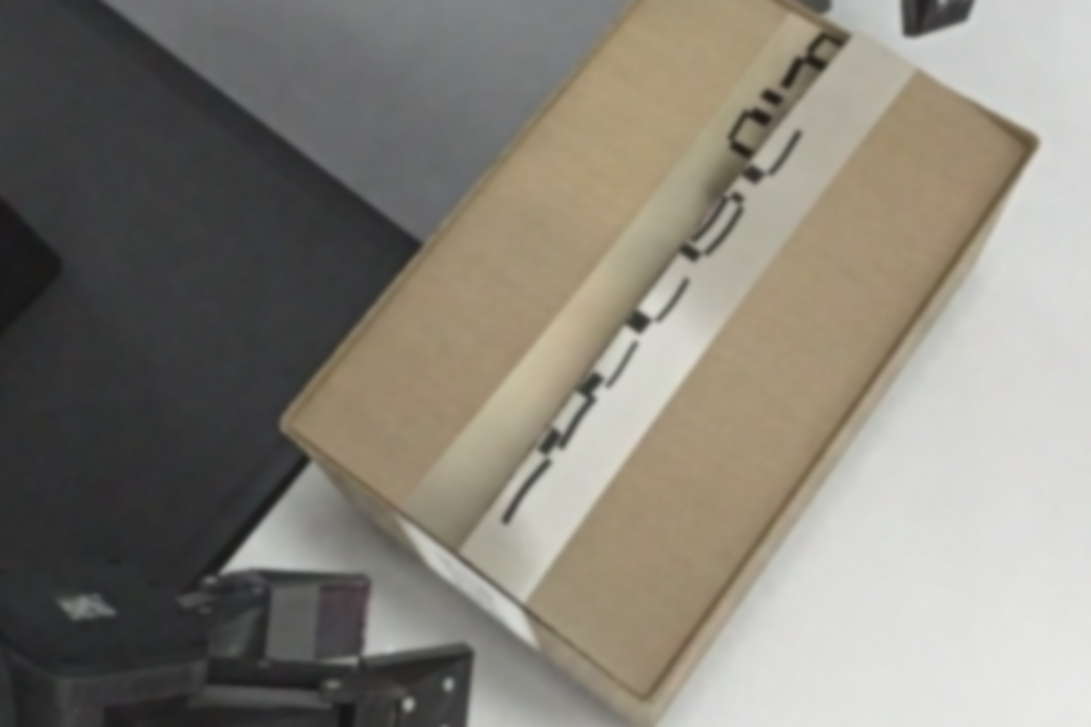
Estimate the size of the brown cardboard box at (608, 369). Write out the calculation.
Actual size ~ 22.3 cm
Opposite edges: (458, 587), (843, 30)
Size in the image = sqrt((843 - 458)**2 + (587 - 30)**2) = 677 px
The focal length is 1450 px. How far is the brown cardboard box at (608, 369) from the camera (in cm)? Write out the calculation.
Depth = focal length * actual size / size in the image = 1450 * 22.3 / 677 = 47.8 cm
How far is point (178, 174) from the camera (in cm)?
127.4
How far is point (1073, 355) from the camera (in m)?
0.54
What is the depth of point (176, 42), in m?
1.60
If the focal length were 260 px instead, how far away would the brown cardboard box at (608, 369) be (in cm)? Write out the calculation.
Depth = focal length * actual size / size in the image = 260 * 22.3 / 677 = 8.6 cm
